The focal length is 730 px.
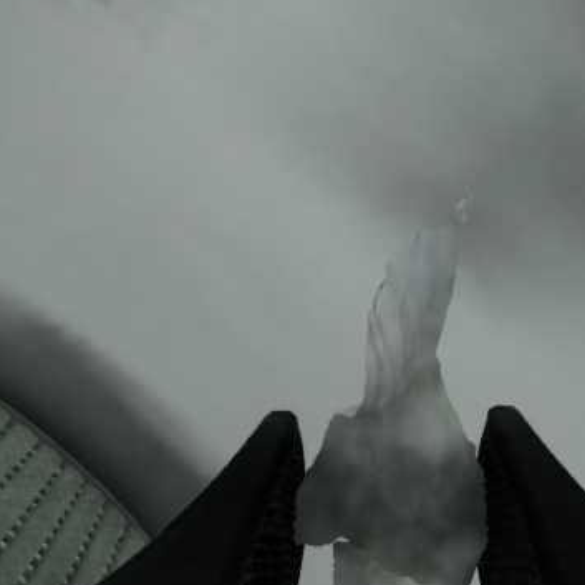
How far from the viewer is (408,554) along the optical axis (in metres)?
0.107

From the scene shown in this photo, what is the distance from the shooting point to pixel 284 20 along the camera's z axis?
0.654 ft

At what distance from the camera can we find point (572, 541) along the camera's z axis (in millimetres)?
76

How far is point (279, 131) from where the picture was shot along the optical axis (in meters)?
0.211

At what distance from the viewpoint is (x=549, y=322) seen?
0.710 feet

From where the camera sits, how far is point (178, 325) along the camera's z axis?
0.240 m

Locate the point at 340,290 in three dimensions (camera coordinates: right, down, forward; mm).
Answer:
(16, -1, 226)

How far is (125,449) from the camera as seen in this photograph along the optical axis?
0.263 m

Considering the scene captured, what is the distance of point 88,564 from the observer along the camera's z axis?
0.234 meters

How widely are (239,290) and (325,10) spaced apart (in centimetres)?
8.7

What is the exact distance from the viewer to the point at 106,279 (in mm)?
239

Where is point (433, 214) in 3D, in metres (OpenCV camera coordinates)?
(0.042, -0.023, 0.211)

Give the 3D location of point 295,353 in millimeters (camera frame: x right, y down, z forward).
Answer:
(2, 20, 237)

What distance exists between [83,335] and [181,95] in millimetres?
85
